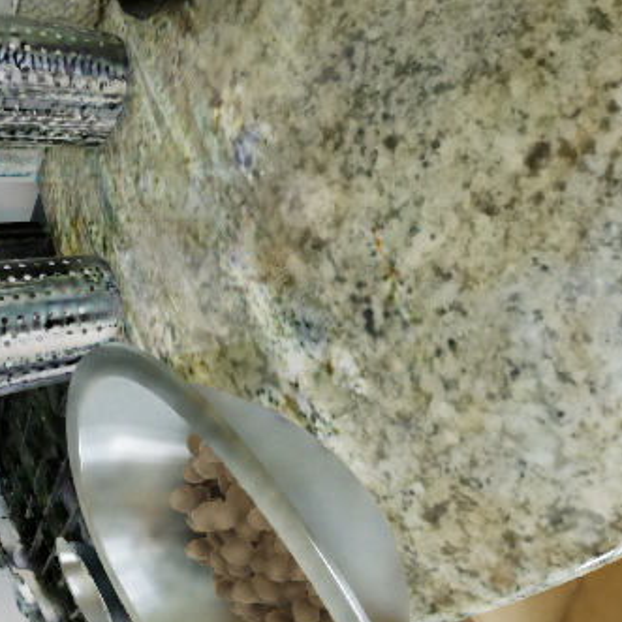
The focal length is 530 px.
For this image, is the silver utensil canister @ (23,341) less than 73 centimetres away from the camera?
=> Yes.
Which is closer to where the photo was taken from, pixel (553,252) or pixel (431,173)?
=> Pixel (553,252).
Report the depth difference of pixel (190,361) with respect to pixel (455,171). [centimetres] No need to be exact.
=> 17 centimetres.
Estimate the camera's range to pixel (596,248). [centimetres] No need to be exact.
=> 20 centimetres.
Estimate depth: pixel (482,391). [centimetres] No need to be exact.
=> 25 centimetres.
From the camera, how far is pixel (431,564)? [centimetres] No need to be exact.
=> 29 centimetres.
